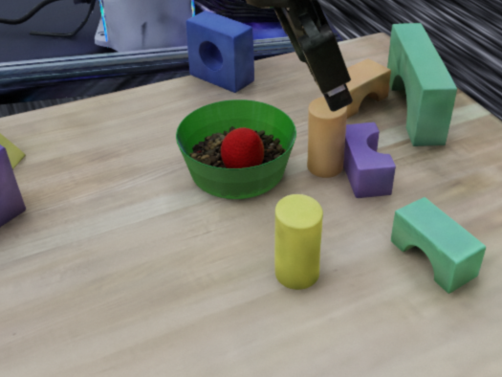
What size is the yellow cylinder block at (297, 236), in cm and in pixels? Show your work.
Actual span: about 8.3 cm
Endpoints: (296, 289), (299, 194)
Apparent span = sqrt((299 - 296)^2 + (289 - 194)^2) = 95 px
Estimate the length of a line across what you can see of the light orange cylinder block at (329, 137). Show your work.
Actual span: about 3.7 cm
Endpoints: (308, 137), (345, 137)
Apparent span = 345 - 308 = 37 px
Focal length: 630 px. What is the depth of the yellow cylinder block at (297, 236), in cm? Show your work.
Depth = focal length * actual span / apparent span = 630 * 8.3 / 95 = 55.0 cm
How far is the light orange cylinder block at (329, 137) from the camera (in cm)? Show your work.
Depth = focal length * actual span / apparent span = 630 * 3.7 / 37 = 63.0 cm
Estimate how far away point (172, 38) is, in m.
1.05
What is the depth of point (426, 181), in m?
0.66
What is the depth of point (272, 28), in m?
1.17
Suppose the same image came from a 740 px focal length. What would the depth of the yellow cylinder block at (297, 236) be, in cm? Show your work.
Depth = focal length * actual span / apparent span = 740 * 8.3 / 95 = 64.7 cm
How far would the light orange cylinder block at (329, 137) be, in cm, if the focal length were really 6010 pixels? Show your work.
Depth = focal length * actual span / apparent span = 6010 * 3.7 / 37 = 601.0 cm
